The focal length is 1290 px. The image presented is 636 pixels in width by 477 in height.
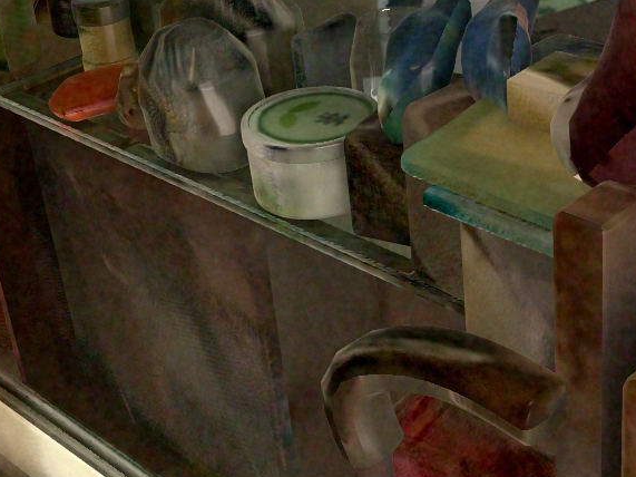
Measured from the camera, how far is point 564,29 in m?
0.856

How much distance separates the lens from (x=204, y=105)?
3.040 feet

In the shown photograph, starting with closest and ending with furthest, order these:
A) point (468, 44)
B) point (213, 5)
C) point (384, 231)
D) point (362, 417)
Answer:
1. point (362, 417)
2. point (468, 44)
3. point (384, 231)
4. point (213, 5)

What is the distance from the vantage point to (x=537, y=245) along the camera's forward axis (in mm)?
596

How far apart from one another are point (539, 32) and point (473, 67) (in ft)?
0.551

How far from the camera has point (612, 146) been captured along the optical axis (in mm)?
495

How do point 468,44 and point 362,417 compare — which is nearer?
point 362,417

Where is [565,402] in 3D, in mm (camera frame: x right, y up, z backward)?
(101, -67, -524)

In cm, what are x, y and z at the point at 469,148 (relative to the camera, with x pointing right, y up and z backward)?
(7.7, 4.6, -65.6)

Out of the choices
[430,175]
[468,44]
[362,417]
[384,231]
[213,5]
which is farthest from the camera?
[213,5]

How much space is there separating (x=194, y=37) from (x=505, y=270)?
1.189 ft

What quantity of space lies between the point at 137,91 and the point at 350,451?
0.493 metres

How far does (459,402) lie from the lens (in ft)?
1.778

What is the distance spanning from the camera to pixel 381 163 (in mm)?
813

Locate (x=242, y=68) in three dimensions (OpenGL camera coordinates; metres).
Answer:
(-0.055, 0.123, -0.933)

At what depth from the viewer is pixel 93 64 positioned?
3.691 ft

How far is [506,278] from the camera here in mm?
667

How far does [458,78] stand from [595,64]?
0.213 metres

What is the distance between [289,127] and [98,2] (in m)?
0.306

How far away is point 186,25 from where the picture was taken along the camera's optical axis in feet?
3.095

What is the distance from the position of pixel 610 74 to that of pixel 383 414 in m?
0.198

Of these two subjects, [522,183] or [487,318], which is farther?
[487,318]
